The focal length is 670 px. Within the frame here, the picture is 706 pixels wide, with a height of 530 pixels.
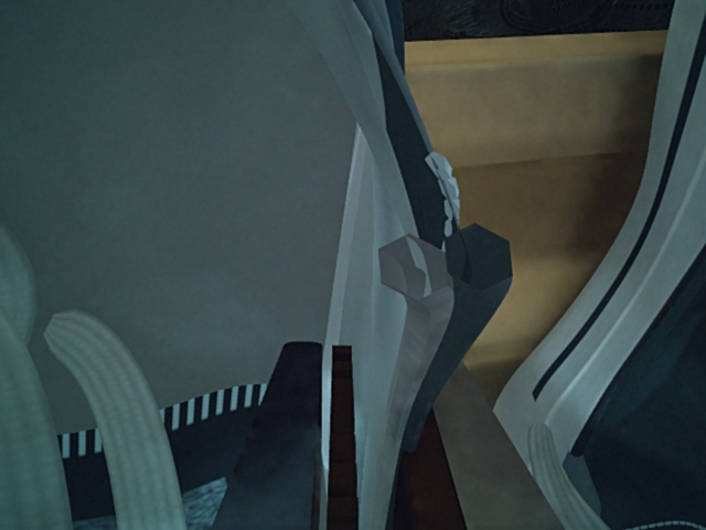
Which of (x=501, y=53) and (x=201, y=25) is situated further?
(x=501, y=53)

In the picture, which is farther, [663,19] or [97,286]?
[663,19]

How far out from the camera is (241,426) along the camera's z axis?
9.1 cm

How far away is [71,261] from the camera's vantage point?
0.243 feet

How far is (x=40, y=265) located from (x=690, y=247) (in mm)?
100

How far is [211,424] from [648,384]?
0.084 m

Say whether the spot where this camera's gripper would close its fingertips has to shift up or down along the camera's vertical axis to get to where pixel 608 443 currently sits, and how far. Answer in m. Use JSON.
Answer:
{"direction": "down", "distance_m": 0.024}

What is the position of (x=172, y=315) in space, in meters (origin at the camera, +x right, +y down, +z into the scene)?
(-0.023, 0.006, 0.085)

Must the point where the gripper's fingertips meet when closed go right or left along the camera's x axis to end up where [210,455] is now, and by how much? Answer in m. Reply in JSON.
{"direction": "left", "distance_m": 0.021}

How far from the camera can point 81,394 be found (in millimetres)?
91

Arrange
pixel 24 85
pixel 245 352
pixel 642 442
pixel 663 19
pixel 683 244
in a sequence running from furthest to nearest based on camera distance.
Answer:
pixel 663 19, pixel 642 442, pixel 683 244, pixel 245 352, pixel 24 85

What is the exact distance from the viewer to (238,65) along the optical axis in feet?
0.209

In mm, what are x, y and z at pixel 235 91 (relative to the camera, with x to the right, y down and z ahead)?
(-12, -17, 66)

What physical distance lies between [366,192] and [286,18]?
20 millimetres

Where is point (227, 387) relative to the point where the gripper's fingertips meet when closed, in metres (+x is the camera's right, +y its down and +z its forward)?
(-0.020, 0.003, 0.028)

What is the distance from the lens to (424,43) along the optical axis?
113mm

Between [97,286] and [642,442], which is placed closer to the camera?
[97,286]

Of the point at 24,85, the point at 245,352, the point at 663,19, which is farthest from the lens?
the point at 663,19

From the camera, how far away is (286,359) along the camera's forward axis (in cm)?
6.6

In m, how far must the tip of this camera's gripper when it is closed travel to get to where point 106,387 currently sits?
0.031

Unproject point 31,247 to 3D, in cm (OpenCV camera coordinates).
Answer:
(-3.4, -0.2, 7.1)

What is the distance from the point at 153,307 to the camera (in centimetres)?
8.3

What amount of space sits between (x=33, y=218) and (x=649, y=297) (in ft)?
0.358

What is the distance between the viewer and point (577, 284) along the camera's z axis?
6.55 inches

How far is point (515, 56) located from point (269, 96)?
0.200 ft

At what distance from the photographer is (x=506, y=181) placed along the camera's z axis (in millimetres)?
134
